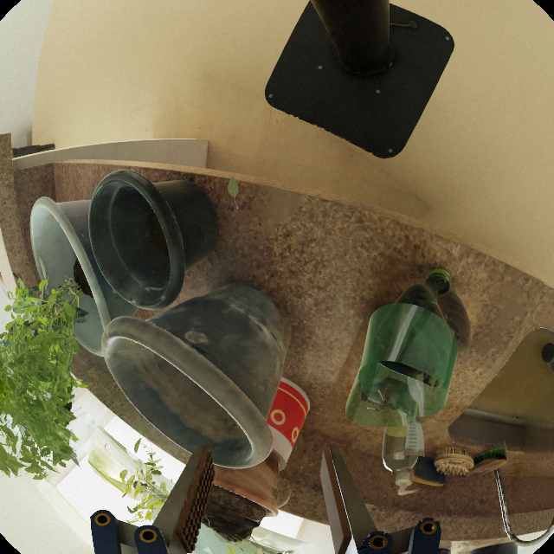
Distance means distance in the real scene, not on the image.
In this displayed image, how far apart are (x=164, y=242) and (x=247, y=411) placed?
0.327 metres

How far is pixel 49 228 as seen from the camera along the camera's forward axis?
1.541 feet

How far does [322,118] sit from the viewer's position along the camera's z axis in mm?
689

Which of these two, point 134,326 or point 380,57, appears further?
point 380,57

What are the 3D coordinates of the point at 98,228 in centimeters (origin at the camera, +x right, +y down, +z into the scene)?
(-28.5, -7.7, 34.2)

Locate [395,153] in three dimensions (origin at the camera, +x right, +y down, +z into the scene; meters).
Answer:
(0.349, -0.365, 0.655)

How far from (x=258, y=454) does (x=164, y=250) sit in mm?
362

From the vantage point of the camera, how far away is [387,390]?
0.251 meters

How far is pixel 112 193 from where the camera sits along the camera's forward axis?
0.314 m

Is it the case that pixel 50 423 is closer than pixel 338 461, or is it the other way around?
pixel 338 461

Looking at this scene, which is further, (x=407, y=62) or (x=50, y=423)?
(x=407, y=62)

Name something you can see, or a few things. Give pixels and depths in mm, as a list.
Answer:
- clear soap pump bottle (394, 442): 377 mm
- leafy green plant (26, 399): 305 mm
- wooden scrub brush (487, 466): 351 mm
- green cut bottle planter (410, 347): 190 mm
- large grey flower pot (206, 398): 410 mm
- dark plastic pot (170, 238): 272 mm

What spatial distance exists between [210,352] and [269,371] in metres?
0.089

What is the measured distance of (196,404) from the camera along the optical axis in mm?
396

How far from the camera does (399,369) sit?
23.9 centimetres

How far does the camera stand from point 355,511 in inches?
2.56

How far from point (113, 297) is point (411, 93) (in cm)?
90.8

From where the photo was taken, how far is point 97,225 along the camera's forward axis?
13.33 inches
